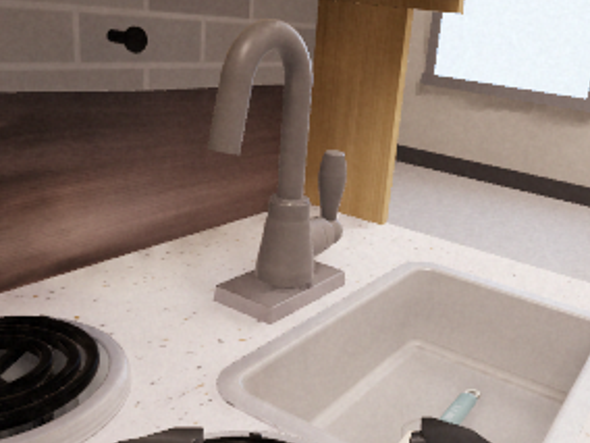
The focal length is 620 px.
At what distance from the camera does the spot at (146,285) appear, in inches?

The depth of the spot at (146,285) is 18 in.

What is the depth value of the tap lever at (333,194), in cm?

The tap lever at (333,194) has a depth from the camera of 48 cm.

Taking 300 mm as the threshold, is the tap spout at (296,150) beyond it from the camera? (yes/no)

yes

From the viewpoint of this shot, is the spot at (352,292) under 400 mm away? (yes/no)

no

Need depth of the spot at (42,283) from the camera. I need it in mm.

The distance from the camera to the spot at (42,283) is 462 mm.

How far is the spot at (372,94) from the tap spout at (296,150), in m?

The Euclidean distance from the spot at (372,94) to the tap spout at (296,150) measures 0.21 m.

